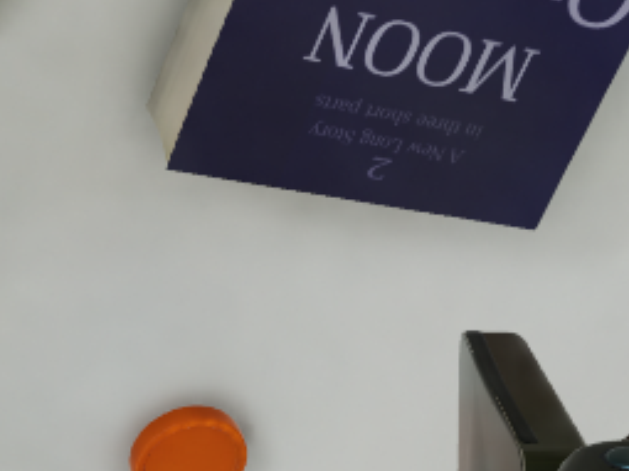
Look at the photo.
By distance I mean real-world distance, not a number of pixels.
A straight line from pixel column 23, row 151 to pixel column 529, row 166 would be 5 inches long.
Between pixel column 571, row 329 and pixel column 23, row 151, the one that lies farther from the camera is pixel column 571, row 329.
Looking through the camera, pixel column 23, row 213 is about 19 inches away.
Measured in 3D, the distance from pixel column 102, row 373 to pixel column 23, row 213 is 2 inches.
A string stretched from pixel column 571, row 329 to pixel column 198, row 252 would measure 5 inches.
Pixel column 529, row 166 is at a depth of 20 inches.
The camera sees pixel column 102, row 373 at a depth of 21 inches.
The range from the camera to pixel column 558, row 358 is 23 inches.
